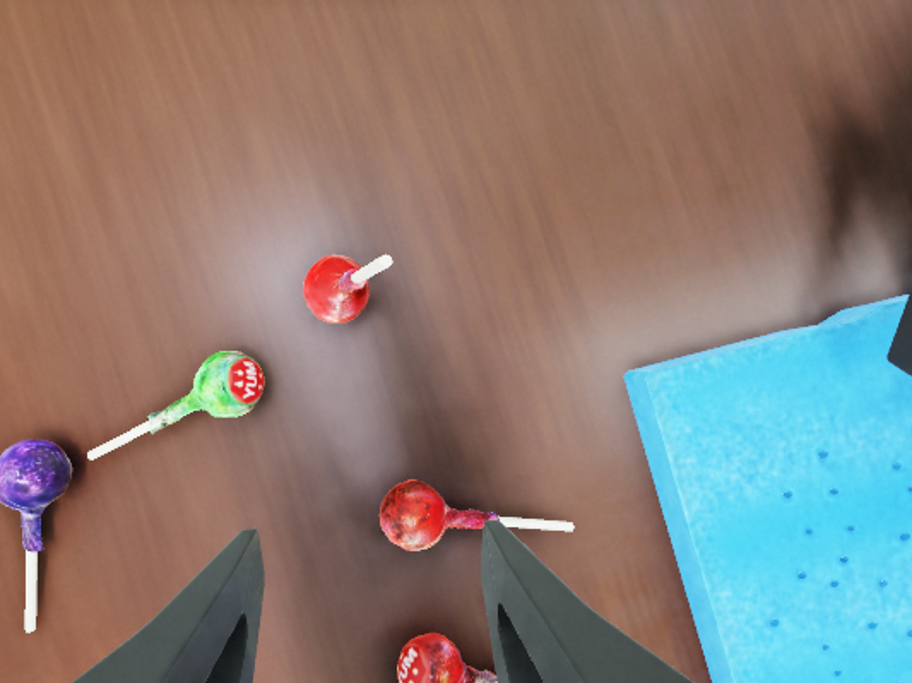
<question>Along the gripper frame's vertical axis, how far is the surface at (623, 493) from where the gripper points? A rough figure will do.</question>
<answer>In the gripper frame, the vertical correction needed to align with the surface at (623, 493) is 7 cm down.</answer>
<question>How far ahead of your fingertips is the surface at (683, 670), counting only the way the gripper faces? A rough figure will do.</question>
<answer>Close to 6 cm.</answer>
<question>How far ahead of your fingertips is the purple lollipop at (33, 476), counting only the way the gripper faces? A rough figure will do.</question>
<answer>Close to 8 cm.</answer>
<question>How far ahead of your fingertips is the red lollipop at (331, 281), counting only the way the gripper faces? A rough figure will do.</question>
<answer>Close to 11 cm.</answer>
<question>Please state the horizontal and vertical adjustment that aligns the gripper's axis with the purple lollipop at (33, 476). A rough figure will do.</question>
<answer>Move the gripper 12 cm to the left and 4 cm down.</answer>
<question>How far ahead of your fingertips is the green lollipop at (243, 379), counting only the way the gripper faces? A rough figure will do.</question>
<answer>Close to 10 cm.</answer>
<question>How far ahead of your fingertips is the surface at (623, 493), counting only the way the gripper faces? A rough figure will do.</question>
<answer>Close to 10 cm.</answer>
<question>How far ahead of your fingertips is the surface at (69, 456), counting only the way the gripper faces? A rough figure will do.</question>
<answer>Close to 11 cm.</answer>
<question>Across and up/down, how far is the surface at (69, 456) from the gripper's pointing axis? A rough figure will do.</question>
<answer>In the gripper's own frame, pointing the fingers straight at the surface at (69, 456) calls for a shift of 12 cm to the left and 5 cm down.</answer>
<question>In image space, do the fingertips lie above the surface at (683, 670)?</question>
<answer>Yes.</answer>
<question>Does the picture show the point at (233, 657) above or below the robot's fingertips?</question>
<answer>In the picture, the point at (233, 657) is below the robot's fingertips.</answer>
